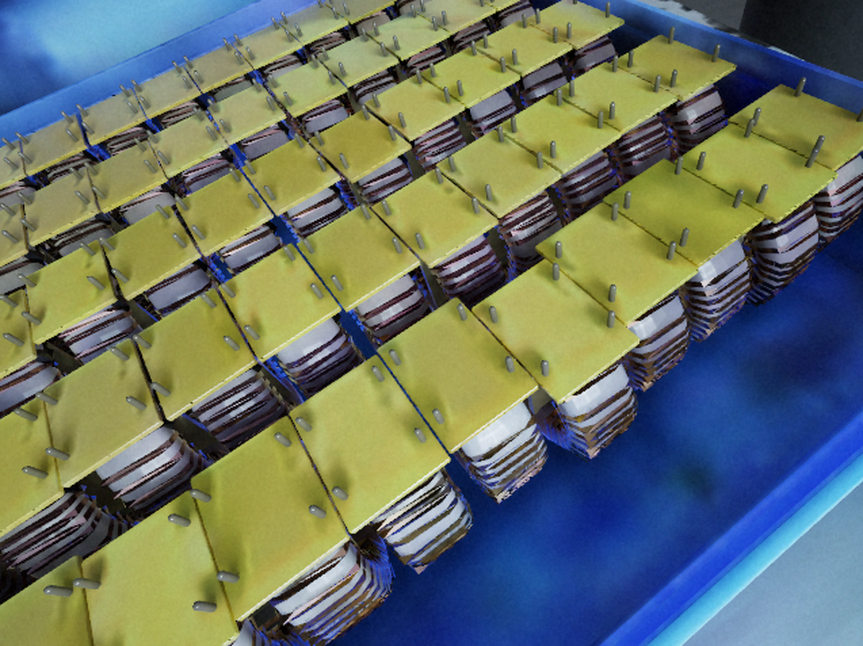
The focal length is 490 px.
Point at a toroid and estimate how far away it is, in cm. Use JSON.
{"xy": [259, 558], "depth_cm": 7.1}
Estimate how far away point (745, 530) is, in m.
0.07
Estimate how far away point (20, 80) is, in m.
0.17
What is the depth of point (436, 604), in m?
0.10
